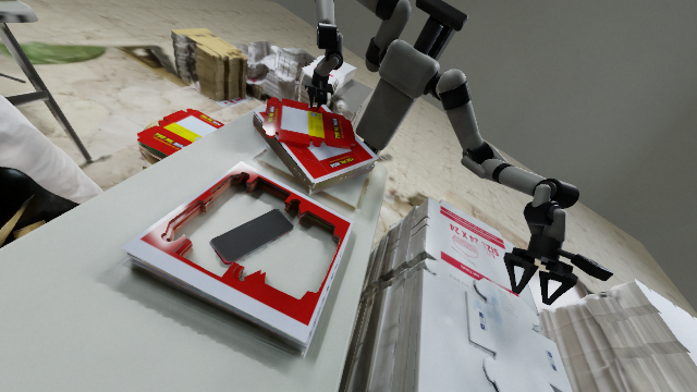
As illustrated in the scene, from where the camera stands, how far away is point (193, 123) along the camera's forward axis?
988 mm

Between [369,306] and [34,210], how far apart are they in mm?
943

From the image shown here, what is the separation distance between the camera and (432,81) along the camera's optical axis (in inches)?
30.37

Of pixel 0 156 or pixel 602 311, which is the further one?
pixel 602 311

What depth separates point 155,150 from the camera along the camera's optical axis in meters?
0.835

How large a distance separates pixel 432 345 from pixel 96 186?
145.7 cm

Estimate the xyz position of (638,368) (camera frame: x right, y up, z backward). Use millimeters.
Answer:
(1331, -792, -975)

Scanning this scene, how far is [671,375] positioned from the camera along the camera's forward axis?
891mm

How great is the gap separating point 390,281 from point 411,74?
0.722 metres

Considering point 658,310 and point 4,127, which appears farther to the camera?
point 658,310

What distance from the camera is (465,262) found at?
59.7 centimetres

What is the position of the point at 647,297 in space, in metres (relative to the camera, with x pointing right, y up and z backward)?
(1.512, -0.515, -1.075)

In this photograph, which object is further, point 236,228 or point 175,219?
point 236,228

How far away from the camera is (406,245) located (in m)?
0.682

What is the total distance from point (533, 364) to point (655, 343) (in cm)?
117.2

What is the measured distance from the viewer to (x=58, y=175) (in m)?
0.754

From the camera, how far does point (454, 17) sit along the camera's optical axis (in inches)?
26.52

